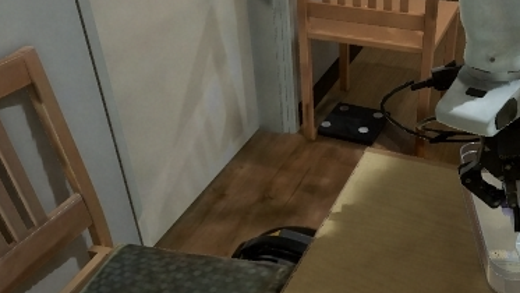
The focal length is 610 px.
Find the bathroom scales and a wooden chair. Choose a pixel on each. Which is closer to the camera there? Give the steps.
Bathroom scales: at (338, 120), depth ≈ 241.1 cm
Wooden chair: at (347, 11), depth ≈ 199.6 cm
Compare the depths: 199.6 < 241.1
Answer: wooden chair
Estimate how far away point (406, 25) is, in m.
1.937
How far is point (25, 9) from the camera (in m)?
1.094
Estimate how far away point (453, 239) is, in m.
0.788
